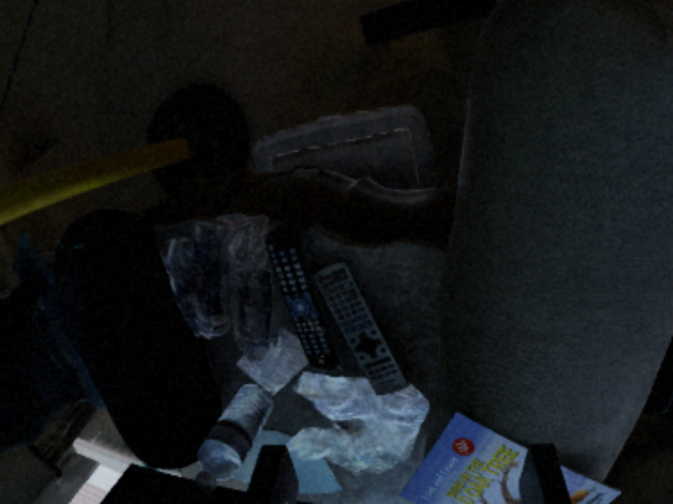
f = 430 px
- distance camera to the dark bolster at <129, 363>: 0.51 m
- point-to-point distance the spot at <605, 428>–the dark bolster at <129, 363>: 0.58 m
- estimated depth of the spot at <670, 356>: 0.45 m
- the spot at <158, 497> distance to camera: 0.63 m
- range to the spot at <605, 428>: 0.37 m
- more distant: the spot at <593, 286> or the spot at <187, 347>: The spot at <187, 347>
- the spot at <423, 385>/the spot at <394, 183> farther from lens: The spot at <394, 183>
